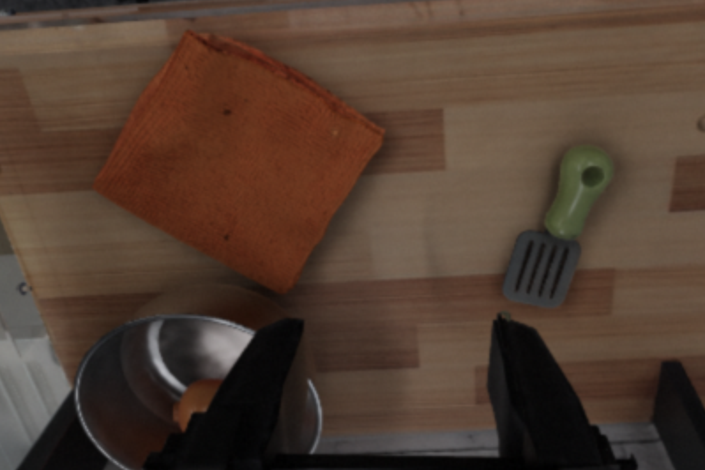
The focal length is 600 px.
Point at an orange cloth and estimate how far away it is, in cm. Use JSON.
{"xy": [232, 177], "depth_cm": 28.1}
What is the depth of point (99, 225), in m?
0.30
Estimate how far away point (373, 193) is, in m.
0.29
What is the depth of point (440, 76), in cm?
26.9
